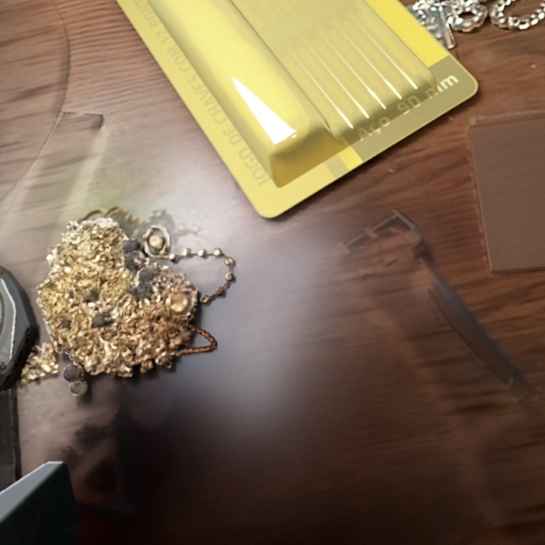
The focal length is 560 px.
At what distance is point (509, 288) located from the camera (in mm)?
163

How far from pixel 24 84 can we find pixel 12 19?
36 millimetres

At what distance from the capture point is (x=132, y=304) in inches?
6.85

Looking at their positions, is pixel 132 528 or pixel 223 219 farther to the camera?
pixel 223 219

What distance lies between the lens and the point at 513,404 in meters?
0.152

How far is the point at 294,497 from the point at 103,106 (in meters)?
0.154

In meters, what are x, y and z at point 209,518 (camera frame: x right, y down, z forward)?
(-0.017, 0.068, 0.156)

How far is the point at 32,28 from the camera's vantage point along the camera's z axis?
9.22 inches

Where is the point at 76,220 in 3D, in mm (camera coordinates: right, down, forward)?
(-66, -17, 192)

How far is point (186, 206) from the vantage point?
0.192m

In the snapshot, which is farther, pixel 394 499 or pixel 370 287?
pixel 370 287

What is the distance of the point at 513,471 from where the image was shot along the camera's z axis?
0.480 ft

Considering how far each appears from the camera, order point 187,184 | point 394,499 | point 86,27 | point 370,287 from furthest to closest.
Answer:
point 86,27 > point 187,184 > point 370,287 > point 394,499

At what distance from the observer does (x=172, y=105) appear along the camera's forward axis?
0.208 meters

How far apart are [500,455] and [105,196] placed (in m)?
0.150

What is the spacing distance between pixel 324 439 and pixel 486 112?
0.390 ft

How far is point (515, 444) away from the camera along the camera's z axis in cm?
14.9

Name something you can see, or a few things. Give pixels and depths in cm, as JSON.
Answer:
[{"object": "silver chain", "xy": [431, 18], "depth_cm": 19.9}]
